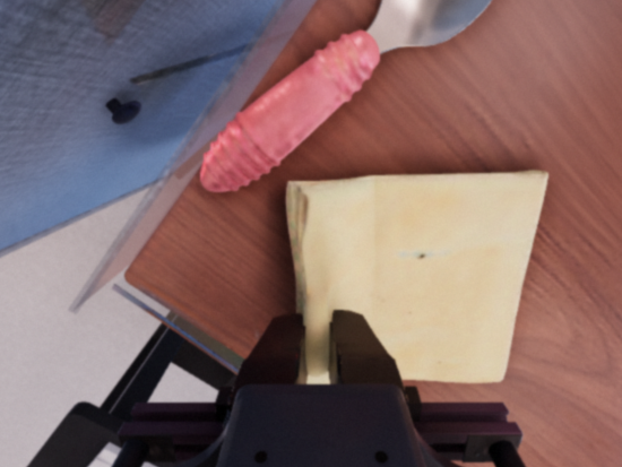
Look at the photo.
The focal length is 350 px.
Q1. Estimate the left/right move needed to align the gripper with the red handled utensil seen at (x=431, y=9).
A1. Approximately 40 millimetres to the right.

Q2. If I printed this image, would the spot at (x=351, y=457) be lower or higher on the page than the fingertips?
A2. In the image, the spot at (x=351, y=457) appears lower than the fingertips.

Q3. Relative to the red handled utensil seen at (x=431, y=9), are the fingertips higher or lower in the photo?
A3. The fingertips are lower in the photo.

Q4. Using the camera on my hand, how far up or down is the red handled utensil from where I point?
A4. Roughly 111 millimetres up.

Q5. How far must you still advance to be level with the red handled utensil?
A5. About 35 millimetres, forward only.

